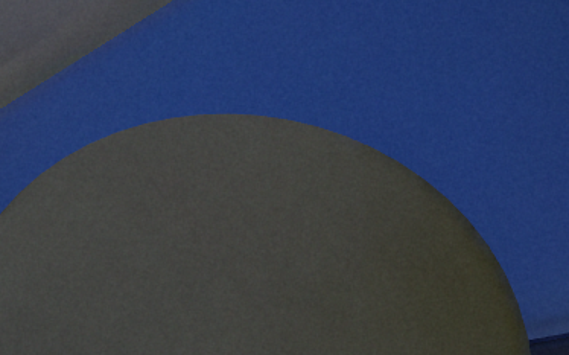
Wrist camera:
> Which is closer to where the photo was taken from, the surface at [361, 335] or the surface at [463, 76]? Tell me briefly.
The surface at [361, 335] is closest.
> what depth is the surface at [455, 98] at
Tell me briefly.
Around 22.0 cm.
> How far is the surface at [496, 145] from where the picture was taken? Tell me briefly.
Maybe 20.3 cm.
> Say how far the surface at [463, 76] is from the surface at [361, 335]. Tell me briefly.
Estimated: 15.6 cm.
> Estimate the distance from the camera to the surface at [151, 310]. Tell me briefly.
7.7 cm from the camera.
